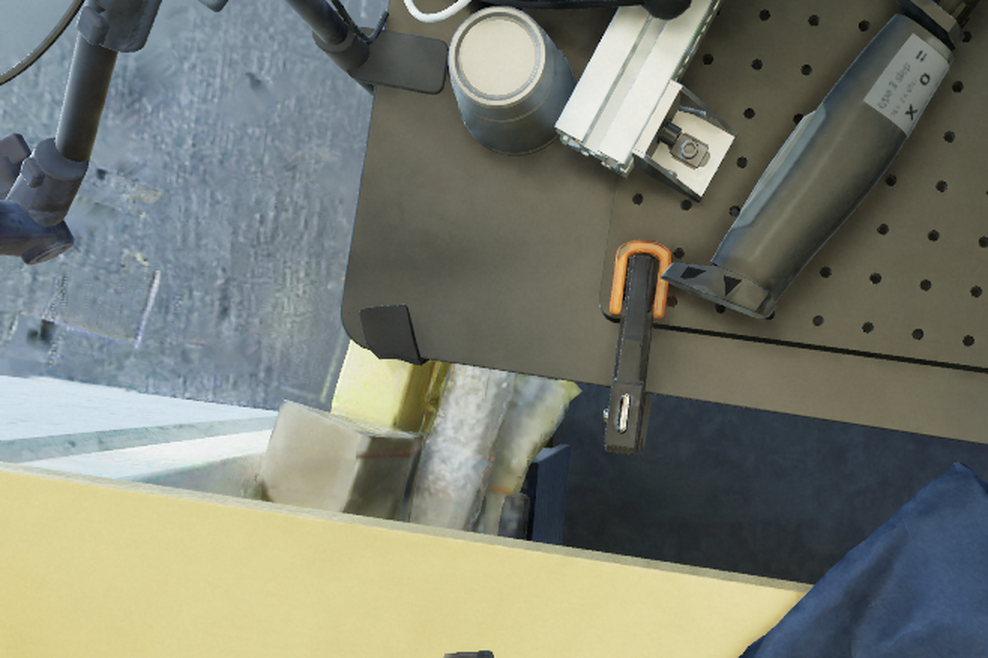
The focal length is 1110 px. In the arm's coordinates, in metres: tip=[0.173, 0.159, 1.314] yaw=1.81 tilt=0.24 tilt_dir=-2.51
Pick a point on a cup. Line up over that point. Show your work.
Cup: at (488, 60)
Going straight down, the gripper lands at: (691, 412)
Error right in the image ≈ -0.099 m
Error up in the image ≈ 0.197 m
Image right, in the arm's axes = (cos(yaw), sin(yaw)) = (cos(1.81), sin(1.81)) = (-0.237, 0.972)
Image up, in the arm's axes = (-sin(yaw), cos(yaw)) = (-0.972, -0.237)
Move = error right · image right + error up · image up = -0.099 · (-0.237, 0.972) + 0.197 · (-0.972, -0.237) = (-0.168, -0.143) m
New position = tip + move = (0.173, 0.159) + (-0.168, -0.143) = (0.005, 0.016) m
Length of the move = √((-0.168)² + (-0.143)²) = 0.221 m
Lined up before the move (within 0.02 m)? 0.221 ≥ 0.02, so no
